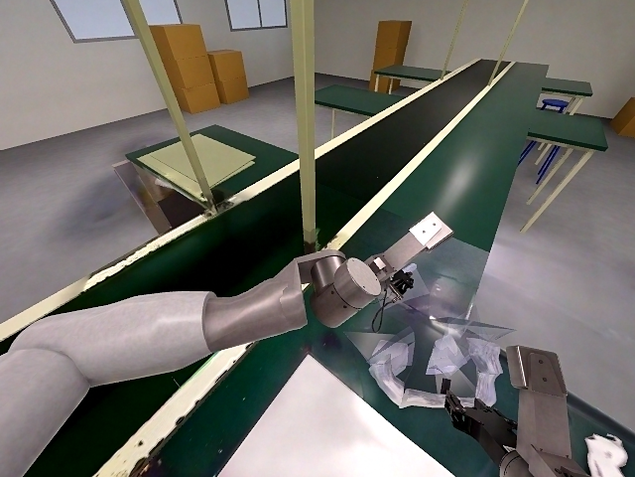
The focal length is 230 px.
The camera's distance to the cream side rail at pixel x=199, y=382 comes out to 516 mm.
The camera's distance to the spot at pixel x=412, y=184 comes out to 1093 mm.
The camera's distance to the crumpled white tissue at pixel x=604, y=450 comes out to 426 mm.
The camera's distance to the spot at pixel x=307, y=191 comes out to 541 mm.
The camera's distance to the spot at pixel x=156, y=257 comes out to 776 mm.
